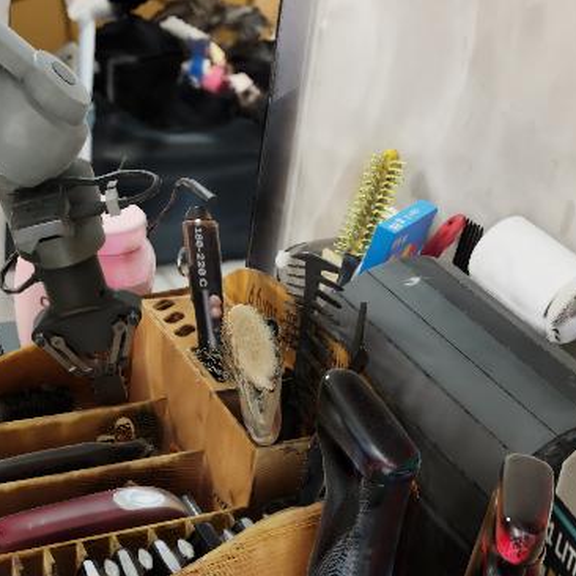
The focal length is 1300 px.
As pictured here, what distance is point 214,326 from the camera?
1.06m

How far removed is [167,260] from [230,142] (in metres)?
0.26

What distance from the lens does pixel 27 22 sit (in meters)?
2.13

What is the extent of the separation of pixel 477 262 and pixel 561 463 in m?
0.24

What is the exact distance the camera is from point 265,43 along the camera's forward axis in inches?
55.17

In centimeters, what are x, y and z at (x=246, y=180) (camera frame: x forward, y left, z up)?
(147.6, 4.7, 12.1)

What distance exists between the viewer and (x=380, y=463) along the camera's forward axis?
2.222 ft

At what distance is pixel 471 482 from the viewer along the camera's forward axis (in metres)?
0.90

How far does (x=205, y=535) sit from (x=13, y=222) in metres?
0.27

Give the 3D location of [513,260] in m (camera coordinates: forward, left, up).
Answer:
(1.053, -0.182, 0.022)

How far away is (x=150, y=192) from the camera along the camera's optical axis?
3.133 feet

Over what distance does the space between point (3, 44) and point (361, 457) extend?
0.42 metres

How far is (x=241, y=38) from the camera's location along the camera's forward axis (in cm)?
145.0

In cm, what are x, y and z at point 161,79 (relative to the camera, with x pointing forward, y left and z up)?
(166.4, 16.1, 26.4)

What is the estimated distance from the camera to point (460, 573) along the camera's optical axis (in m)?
0.91

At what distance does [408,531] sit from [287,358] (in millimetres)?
185

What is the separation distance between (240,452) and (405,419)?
127 mm

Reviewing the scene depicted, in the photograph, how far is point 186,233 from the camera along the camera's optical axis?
106.6 centimetres
